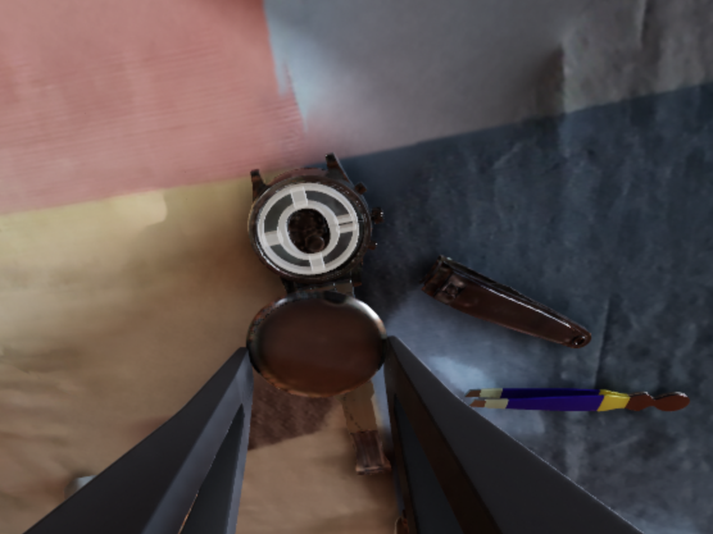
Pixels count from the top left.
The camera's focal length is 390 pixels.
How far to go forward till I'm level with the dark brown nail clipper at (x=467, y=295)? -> 3.8 cm along the approach axis.
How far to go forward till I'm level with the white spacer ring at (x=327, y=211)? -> 4.0 cm along the approach axis.
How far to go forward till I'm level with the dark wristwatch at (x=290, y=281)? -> 4.2 cm along the approach axis.
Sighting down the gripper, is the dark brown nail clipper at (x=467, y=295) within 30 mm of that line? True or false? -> false
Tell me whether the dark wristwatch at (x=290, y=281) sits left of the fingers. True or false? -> true
